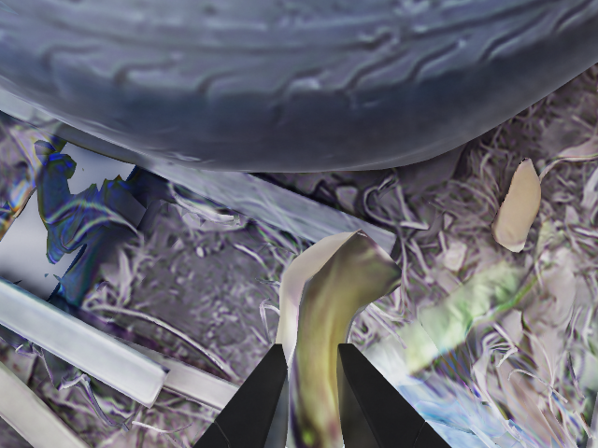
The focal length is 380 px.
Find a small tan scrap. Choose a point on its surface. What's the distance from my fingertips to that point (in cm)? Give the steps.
Where the fingertips would meet: at (308, 359), depth ~ 10.6 cm
Small tan scrap: at (528, 194), depth ~ 31.7 cm
Forward = object depth - fingertip depth = 31.7 - 10.6 = 21.1 cm
Right of the fingertips ~ 18.7 cm
Down from the fingertips ~ -6.2 cm
Total distance = sqrt(forward**2 + right**2 + down**2) = sqrt(21.1**2 + 18.7**2 + (-6.2)**2) = 28.9 cm
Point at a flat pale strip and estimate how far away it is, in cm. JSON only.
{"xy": [49, 322], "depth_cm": 29.3}
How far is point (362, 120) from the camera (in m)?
0.158
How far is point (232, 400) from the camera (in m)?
0.077
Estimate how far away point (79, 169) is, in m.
0.328
